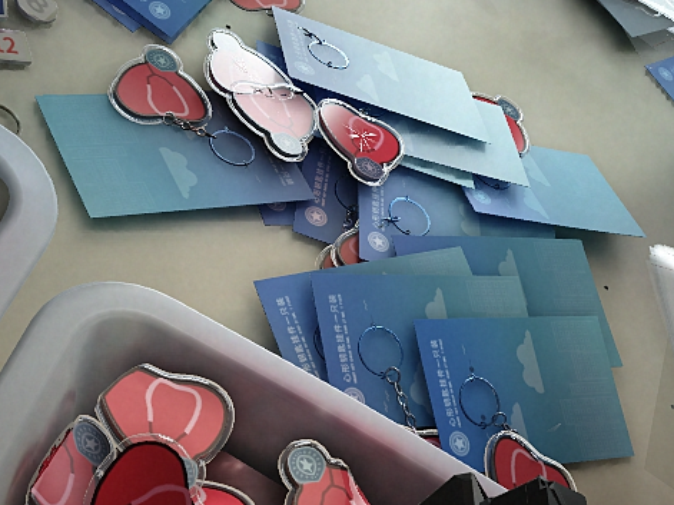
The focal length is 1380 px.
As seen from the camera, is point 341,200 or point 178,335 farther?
point 341,200

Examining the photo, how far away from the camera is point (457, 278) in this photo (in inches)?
28.58

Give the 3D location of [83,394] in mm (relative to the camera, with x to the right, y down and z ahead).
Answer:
(-99, 56, 541)

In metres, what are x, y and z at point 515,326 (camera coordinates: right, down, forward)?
(0.095, 0.040, 0.729)

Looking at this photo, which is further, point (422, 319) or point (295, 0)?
point (295, 0)

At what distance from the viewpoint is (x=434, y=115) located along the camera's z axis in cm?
80.4

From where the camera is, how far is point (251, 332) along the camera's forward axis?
67.1cm

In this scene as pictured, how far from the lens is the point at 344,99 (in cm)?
78.8

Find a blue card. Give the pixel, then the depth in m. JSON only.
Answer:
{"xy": [302, 55], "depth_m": 0.786}

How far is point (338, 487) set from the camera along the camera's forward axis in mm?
543

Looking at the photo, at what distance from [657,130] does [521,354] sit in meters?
0.297

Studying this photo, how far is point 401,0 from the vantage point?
2.959 feet

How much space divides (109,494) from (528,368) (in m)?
0.296

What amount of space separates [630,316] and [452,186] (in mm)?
136

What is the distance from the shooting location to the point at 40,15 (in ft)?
2.389

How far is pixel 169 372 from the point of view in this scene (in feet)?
1.797

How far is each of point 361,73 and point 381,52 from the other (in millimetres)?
43

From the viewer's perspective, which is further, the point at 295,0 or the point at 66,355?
the point at 295,0
